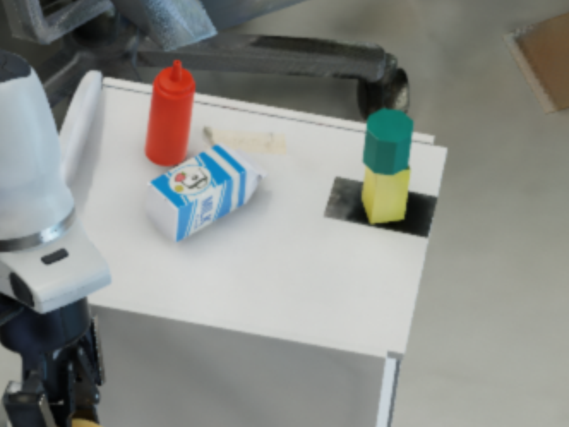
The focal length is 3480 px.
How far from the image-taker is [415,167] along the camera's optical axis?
2.924 meters

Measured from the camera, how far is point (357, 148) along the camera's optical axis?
9.627 feet

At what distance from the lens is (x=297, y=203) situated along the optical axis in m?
2.886

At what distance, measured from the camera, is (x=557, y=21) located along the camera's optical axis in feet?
13.948

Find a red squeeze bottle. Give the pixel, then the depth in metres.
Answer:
[170, 83], 2.841 metres

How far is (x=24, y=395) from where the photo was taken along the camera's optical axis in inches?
104.01

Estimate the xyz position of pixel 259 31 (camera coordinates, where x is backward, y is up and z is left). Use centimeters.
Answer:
(-421.2, 22.0, 3.0)

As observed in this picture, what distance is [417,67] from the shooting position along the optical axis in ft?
13.743

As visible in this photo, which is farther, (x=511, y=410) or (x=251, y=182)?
(x=511, y=410)

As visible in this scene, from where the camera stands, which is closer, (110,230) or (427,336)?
(110,230)

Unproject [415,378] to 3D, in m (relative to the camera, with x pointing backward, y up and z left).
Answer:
(-3.852, -0.182, -0.145)

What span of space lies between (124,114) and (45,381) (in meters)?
0.357

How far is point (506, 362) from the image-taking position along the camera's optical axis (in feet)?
12.721

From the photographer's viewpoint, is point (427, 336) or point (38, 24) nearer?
point (38, 24)

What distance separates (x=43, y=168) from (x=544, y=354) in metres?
1.392

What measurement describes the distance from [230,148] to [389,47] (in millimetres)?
1306

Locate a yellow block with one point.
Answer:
(389, 198)

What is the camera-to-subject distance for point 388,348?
9.132ft

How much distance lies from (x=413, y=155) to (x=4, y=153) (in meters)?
0.480
